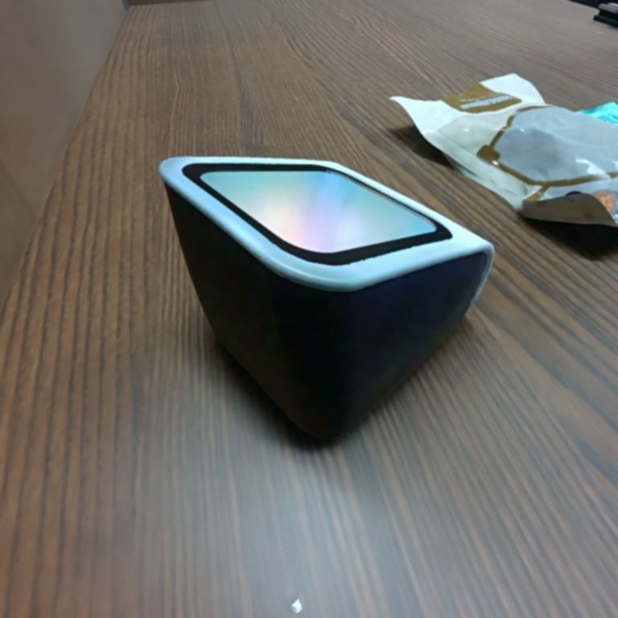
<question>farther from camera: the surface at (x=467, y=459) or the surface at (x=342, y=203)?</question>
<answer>surface at (x=342, y=203)</answer>
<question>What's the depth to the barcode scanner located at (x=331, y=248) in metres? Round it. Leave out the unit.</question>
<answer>0.17</answer>
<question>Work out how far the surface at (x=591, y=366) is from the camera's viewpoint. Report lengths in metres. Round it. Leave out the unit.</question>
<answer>0.18</answer>
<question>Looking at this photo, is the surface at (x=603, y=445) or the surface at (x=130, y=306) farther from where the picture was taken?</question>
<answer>surface at (x=130, y=306)</answer>
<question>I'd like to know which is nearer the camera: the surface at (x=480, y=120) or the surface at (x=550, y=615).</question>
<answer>surface at (x=550, y=615)</answer>
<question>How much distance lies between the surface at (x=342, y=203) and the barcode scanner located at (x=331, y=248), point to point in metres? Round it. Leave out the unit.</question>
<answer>0.02</answer>
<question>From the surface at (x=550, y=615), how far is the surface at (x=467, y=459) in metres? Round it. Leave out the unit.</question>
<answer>0.05</answer>
